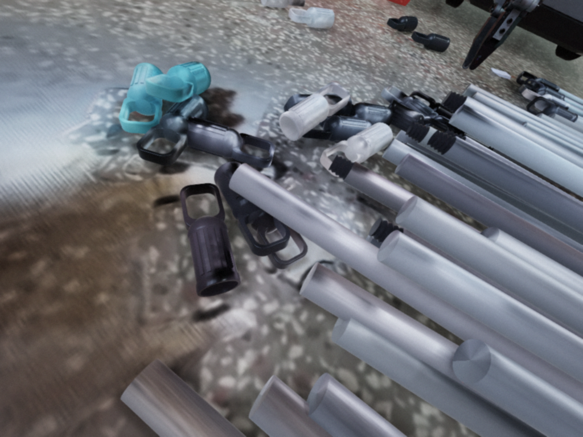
- Work out how far the teal plastic cap at [178, 81] is from the camera's viewpoint. Answer in millimeters.
= 214
- Find the distance between the loose dark gray hanger at [175, 130] and the teal plastic cap at [178, 81]. Answer in millimeters.
= 48
- the depth at the loose dark gray hanger at [175, 130] in millimeters?
= 203
- What's the range from the camera to the loose white hanger at [366, 144] in millimeters?
= 230
- how far away is point [466, 207] from the camera in this shot
Answer in millimeters.
= 214
- Give me the depth of point [554, 149]. Answer in millimeters.
= 254
